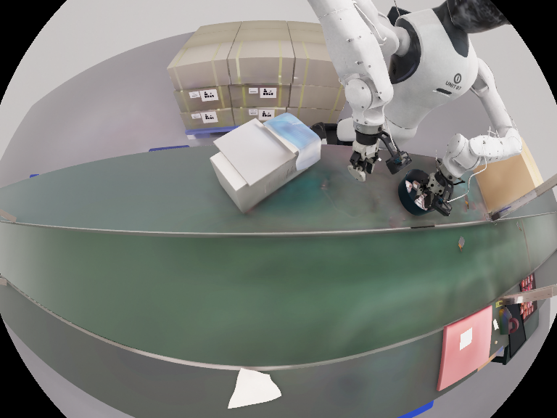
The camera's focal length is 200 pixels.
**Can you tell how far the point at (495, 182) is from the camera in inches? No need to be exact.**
24 inches

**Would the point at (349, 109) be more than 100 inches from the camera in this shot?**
no

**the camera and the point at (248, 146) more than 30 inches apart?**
no

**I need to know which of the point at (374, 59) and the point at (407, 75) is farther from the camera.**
the point at (407, 75)

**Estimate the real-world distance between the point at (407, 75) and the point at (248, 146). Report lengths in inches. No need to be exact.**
22 inches

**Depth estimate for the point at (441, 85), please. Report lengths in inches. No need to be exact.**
15 inches

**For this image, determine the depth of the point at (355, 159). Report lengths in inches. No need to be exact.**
19 inches

